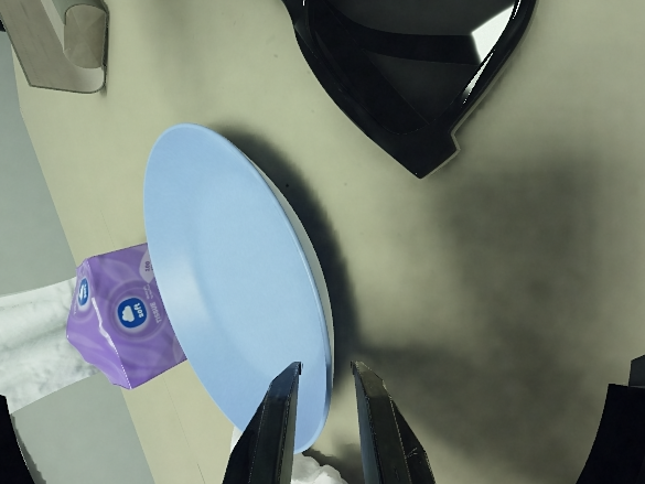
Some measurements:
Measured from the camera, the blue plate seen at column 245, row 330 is 0.211 m away.
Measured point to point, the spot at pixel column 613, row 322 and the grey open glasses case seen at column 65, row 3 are 0.363 m apart.
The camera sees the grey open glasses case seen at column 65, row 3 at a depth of 0.225 m.
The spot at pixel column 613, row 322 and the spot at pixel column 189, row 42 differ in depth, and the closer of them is the spot at pixel column 613, row 322.
